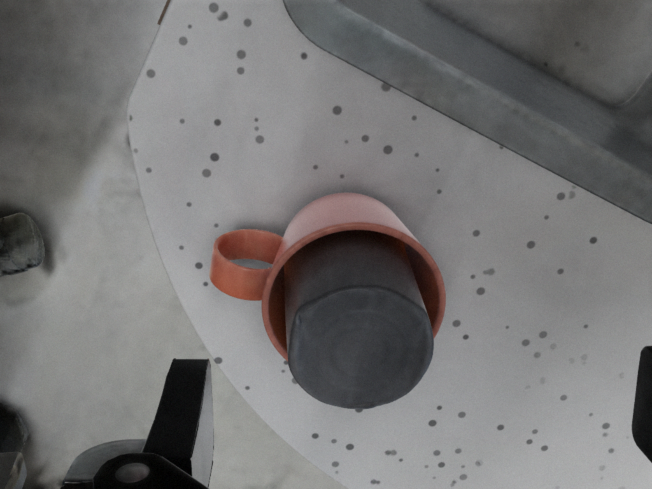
### Check whether the distance from the camera to the coral-pink cup @ (265, 285) is below 11 centimetres.
No

### Determine whether point (170, 356) is located at a distance greater than 50 centimetres from the camera.
Yes

### What's the depth to point (262, 297), in cm? A rough figure will do.
25

### Estimate depth: point (2, 121). I need it in cm. A rough figure will do.
82

### How far back from the lens is point (54, 367), in cm? A rough figure will do.
96

